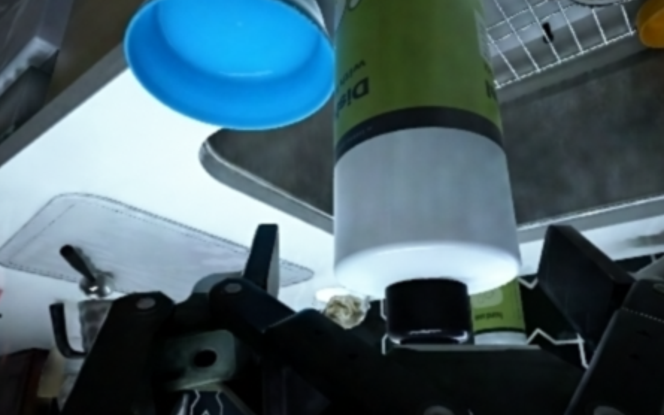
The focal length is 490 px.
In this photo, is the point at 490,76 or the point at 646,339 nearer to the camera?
the point at 646,339

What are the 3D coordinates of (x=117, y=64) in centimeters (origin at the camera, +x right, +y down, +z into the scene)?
(-15.4, -10.2, 35.1)

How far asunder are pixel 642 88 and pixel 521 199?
0.614 feet

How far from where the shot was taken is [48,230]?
1.995 feet

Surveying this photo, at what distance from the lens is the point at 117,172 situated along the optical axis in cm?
47.3

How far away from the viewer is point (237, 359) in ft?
0.373

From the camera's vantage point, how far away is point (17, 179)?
489 millimetres

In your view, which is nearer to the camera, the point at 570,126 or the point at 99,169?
the point at 99,169

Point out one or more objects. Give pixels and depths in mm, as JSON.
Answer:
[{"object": "green white bottle", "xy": [396, 227], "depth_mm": 145}, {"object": "metal sink grid", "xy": [546, 33], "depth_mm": 621}]

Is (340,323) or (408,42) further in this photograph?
(340,323)

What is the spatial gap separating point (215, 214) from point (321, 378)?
19.67 inches

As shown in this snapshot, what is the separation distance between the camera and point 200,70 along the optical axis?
323 mm

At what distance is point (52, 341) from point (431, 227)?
5.248 feet

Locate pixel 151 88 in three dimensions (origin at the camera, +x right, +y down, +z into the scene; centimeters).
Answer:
(-10.9, -7.1, 29.5)

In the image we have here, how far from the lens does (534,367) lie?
9.5 cm

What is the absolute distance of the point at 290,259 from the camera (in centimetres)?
71.0

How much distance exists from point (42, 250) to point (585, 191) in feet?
2.362

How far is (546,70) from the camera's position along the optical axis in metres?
0.684
